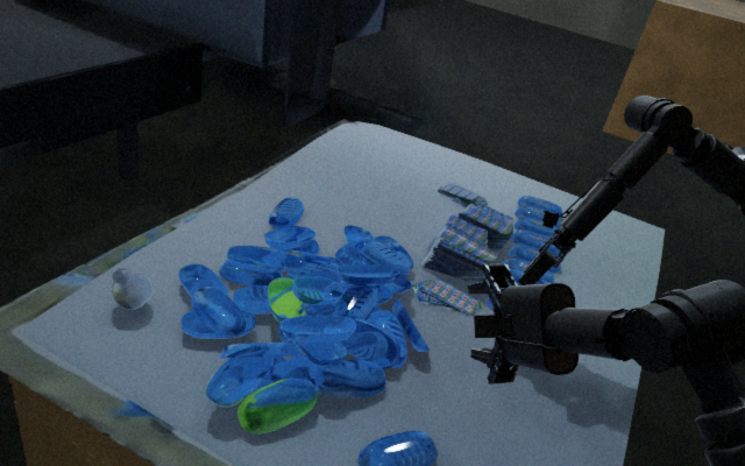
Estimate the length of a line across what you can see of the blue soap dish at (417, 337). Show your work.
Physical size ≈ 9.9 cm
Edges: (394, 302), (423, 351)
Size in the image = √((423 − 394)² + (351 − 302)²) = 57 px
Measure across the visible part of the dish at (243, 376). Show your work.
Physical size ≈ 5.6 cm
Edges: (225, 362), (253, 390)
Size in the image = √((253 − 225)² + (390 − 362)²) = 40 px
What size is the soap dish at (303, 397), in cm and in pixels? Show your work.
Physical size ≈ 10.9 cm
Edges: (240, 423), (314, 386)
Size in the image = √((314 − 240)² + (423 − 386)²) = 83 px
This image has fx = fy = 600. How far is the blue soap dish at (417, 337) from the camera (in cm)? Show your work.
Distance = focal length × physical size ÷ size in the image = 600 × 9.9 ÷ 57 = 104.2 cm
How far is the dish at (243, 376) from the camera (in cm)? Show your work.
Distance = focal length × physical size ÷ size in the image = 600 × 5.6 ÷ 40 = 84.0 cm
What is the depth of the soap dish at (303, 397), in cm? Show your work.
Distance = focal length × physical size ÷ size in the image = 600 × 10.9 ÷ 83 = 78.8 cm
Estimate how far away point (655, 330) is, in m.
0.501
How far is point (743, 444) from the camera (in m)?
0.485
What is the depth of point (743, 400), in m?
0.482
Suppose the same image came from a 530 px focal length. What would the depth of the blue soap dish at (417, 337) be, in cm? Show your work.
Distance = focal length × physical size ÷ size in the image = 530 × 9.9 ÷ 57 = 92.1 cm
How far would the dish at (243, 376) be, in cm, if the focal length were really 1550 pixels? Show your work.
Distance = focal length × physical size ÷ size in the image = 1550 × 5.6 ÷ 40 = 217.0 cm
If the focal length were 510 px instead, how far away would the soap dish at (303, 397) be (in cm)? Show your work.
Distance = focal length × physical size ÷ size in the image = 510 × 10.9 ÷ 83 = 67.0 cm
